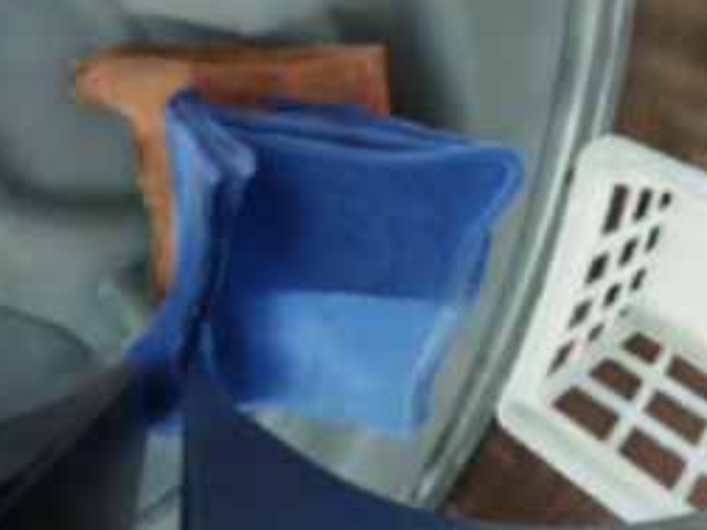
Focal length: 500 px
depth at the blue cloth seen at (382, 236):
0.101 metres
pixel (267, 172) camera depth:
0.098 metres
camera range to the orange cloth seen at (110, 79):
0.112 metres
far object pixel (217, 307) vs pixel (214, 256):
pixel (217, 307)
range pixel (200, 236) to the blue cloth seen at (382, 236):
0.038 metres
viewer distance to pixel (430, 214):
0.095 metres
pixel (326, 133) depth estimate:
0.092 metres
